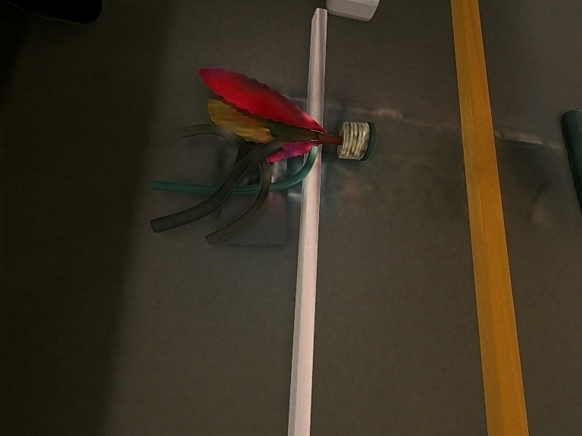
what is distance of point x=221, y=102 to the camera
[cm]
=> 20.0cm.
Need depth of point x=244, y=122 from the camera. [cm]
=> 20.1cm.
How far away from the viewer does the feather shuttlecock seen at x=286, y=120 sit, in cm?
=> 20.4cm.
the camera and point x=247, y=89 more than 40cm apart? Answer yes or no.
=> No.
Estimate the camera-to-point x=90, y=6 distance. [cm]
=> 19.9cm.
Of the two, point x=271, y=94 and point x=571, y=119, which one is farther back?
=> Point x=571, y=119.
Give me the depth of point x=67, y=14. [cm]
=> 17.8cm.
